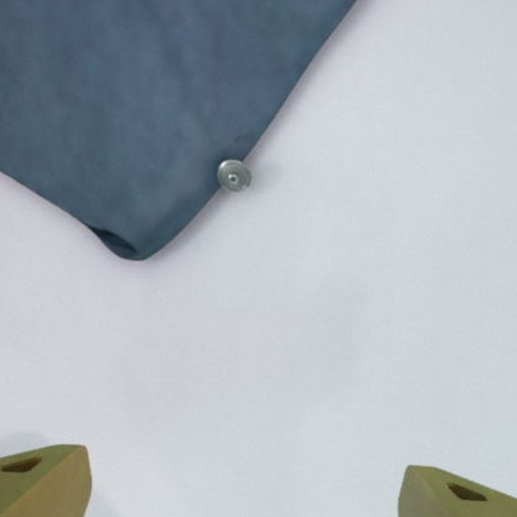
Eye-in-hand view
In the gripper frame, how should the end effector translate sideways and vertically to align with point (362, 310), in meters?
Right by 0.057m, down by 0.048m.
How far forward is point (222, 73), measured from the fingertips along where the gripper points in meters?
Roughly 0.202m.
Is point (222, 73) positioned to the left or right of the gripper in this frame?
Left.
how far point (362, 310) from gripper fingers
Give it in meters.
Roughly 0.184m.
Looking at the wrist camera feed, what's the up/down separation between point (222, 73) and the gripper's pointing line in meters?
Up by 0.075m.
